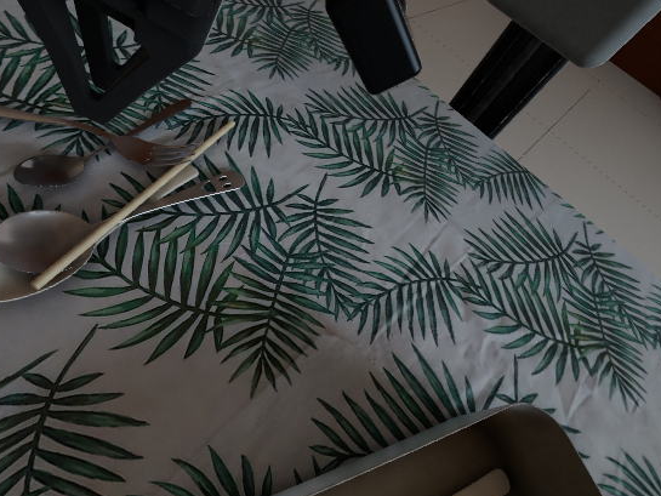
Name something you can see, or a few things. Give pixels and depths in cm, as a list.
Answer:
- steel fork [140,150]: 28.5 cm
- steel spoon [72,170]: 25.8 cm

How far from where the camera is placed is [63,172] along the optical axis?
0.836ft

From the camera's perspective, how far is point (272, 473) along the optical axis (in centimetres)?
21.8

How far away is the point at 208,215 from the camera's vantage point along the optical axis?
0.929 feet

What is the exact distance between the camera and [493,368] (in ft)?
1.01

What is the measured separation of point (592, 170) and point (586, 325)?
5.078ft

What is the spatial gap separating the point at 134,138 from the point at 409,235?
0.24 m

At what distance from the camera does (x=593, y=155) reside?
1.70m

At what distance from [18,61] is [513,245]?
46.8 cm

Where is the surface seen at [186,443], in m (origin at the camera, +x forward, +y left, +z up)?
(0.209, 0.080, -0.107)

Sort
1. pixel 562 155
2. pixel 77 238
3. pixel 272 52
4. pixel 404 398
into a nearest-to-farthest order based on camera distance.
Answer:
1. pixel 77 238
2. pixel 404 398
3. pixel 272 52
4. pixel 562 155

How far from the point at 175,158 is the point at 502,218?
31.7 cm

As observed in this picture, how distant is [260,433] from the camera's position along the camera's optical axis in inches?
8.86

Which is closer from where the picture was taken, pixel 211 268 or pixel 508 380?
pixel 211 268

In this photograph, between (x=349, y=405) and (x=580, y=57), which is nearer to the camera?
(x=349, y=405)

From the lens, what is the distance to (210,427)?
8.54 inches

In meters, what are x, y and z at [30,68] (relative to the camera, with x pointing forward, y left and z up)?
(0.290, 0.248, 0.148)

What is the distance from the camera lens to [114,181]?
269 mm
